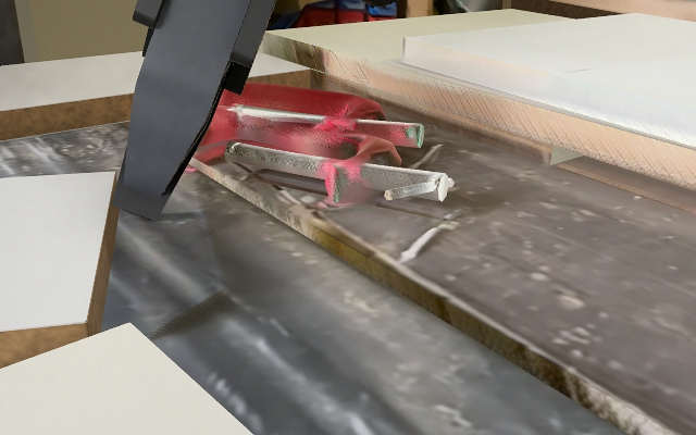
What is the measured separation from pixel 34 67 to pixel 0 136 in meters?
0.114

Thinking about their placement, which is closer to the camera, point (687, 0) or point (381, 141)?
point (381, 141)

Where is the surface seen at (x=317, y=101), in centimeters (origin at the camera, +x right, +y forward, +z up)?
(-1.8, 42.1, 6.7)

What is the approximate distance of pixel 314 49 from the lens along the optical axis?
20.40 inches

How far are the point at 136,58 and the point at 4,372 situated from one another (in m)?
0.391

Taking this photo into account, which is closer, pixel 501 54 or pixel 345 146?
pixel 345 146

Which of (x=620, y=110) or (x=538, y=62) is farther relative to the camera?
(x=538, y=62)

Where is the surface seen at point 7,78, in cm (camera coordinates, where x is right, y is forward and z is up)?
(-21.6, 46.0, 8.8)

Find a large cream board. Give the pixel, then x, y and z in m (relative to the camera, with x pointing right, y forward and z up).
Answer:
(633, 150), at (0.129, 0.327, 0.030)

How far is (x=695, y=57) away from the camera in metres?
0.412

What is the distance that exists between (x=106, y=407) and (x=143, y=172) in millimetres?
99

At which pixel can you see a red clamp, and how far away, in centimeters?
(365,164), 31.4 centimeters

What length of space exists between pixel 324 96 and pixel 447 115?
72 millimetres

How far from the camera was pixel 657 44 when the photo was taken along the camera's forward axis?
0.451 meters

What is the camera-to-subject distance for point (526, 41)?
0.451m

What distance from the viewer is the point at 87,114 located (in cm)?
41.9

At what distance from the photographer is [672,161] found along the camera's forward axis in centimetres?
31.3

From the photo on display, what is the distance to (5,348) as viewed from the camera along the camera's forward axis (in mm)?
193

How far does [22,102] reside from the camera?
0.406m
